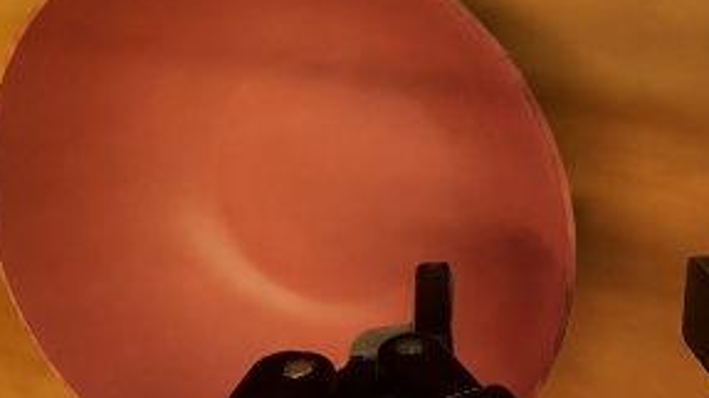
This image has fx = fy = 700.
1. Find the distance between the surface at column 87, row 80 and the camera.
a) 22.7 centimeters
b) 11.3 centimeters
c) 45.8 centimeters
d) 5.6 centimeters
a
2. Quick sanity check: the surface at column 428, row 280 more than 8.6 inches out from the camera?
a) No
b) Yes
a
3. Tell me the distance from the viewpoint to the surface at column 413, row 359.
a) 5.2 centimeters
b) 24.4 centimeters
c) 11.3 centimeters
c
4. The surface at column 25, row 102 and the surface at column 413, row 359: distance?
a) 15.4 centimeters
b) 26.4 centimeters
a
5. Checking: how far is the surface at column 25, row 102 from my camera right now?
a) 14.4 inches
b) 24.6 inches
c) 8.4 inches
c
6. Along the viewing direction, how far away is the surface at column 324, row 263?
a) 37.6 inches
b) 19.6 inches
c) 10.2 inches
c
